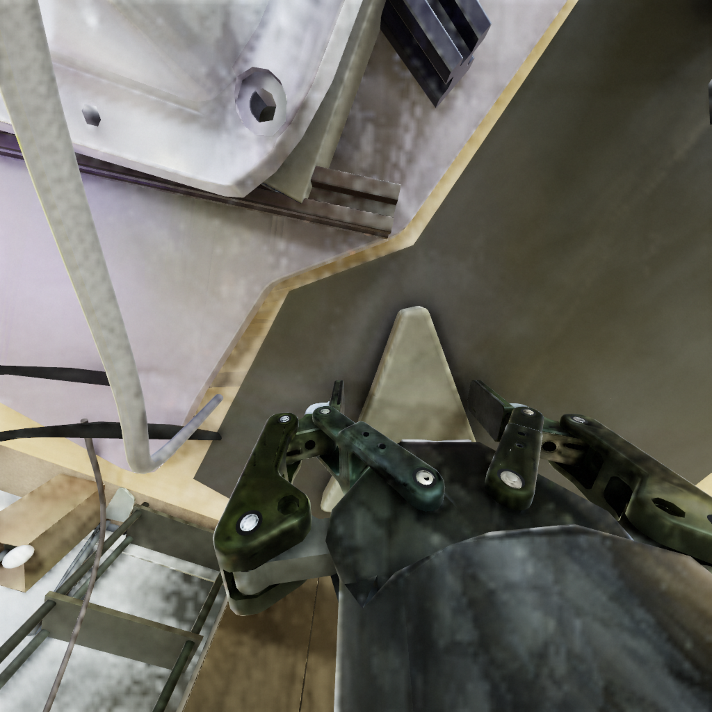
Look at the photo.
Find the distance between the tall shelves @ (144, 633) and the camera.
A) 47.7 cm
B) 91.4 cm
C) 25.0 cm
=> B
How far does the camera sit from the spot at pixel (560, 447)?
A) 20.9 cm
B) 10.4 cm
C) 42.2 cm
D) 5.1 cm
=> B
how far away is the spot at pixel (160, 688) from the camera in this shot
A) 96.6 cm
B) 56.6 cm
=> A
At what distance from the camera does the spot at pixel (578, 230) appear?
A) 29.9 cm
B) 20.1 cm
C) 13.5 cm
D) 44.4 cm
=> C
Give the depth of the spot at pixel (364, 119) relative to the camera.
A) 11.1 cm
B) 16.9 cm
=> A
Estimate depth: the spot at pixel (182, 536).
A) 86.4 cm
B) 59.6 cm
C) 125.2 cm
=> C
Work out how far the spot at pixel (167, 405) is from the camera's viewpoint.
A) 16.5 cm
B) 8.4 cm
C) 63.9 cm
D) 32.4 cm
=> A
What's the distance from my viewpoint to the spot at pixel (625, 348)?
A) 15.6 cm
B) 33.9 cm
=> A
